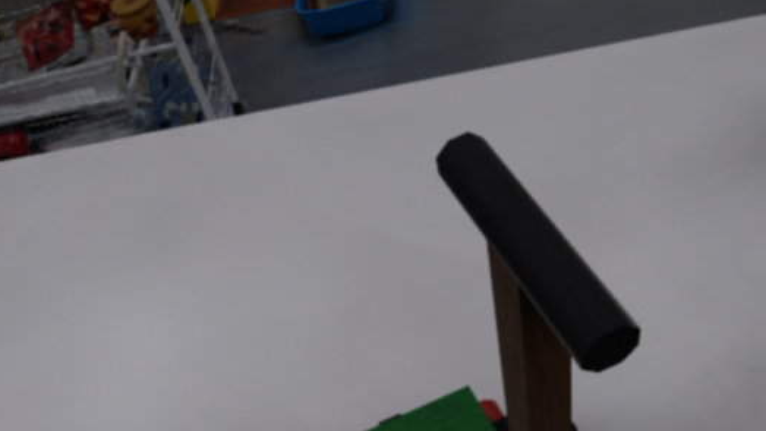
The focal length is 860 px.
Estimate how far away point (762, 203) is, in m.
0.588
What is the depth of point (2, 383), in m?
0.666
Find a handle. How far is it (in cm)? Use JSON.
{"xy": [547, 299], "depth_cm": 25.1}
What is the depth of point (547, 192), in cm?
64.2
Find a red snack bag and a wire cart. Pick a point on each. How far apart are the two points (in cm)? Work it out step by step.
Red snack bag: at (37, 37), depth ~ 171.4 cm
Wire cart: at (204, 101), depth ~ 177.3 cm
Gap in the image plane ~ 34.4 cm
Depth gap = 177.3 - 171.4 = 5.9 cm
Distance = sqrt(gap in the image plane**2 + depth gap**2) = sqrt(34.4**2 + 5.9**2) = 34.9 cm
